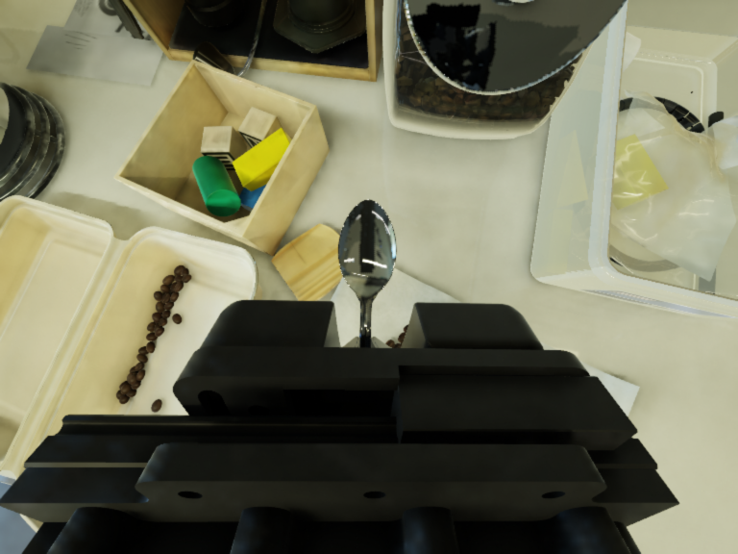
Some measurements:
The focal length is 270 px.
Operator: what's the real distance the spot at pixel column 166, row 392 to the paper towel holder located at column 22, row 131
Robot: 12.6 in
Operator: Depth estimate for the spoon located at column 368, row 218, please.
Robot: 6.2 in
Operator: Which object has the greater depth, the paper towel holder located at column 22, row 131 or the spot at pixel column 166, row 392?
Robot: the paper towel holder located at column 22, row 131
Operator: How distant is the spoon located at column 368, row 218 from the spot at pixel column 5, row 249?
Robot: 15.1 in
